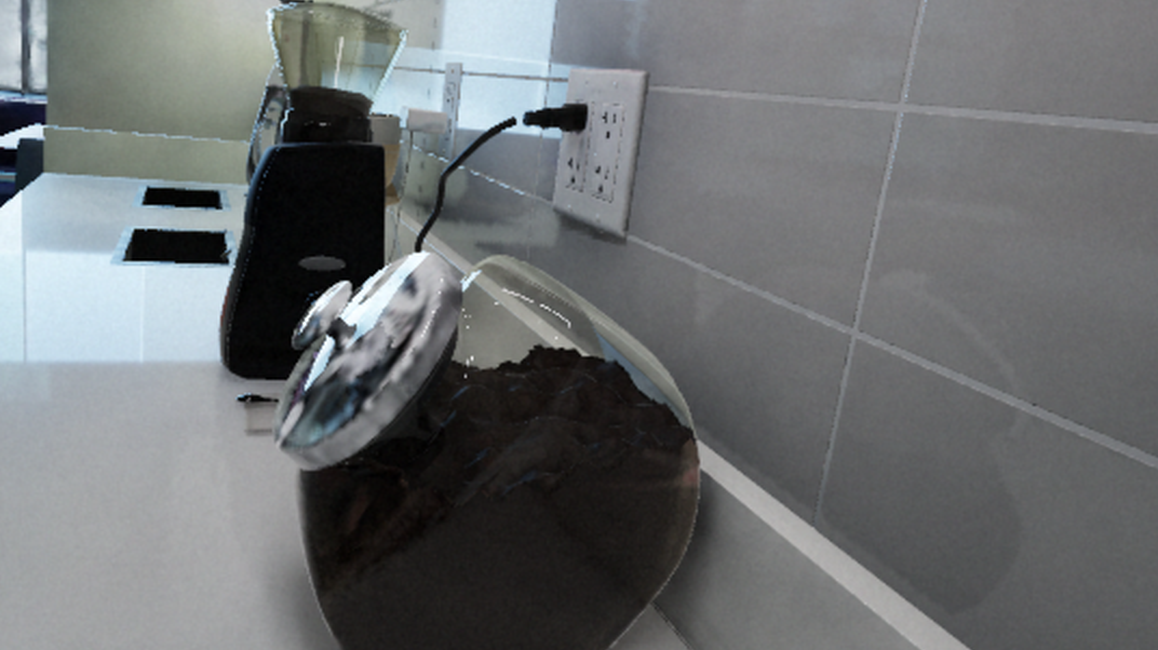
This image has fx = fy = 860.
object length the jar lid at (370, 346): 12.7 centimetres
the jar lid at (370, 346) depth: 42.5 centimetres
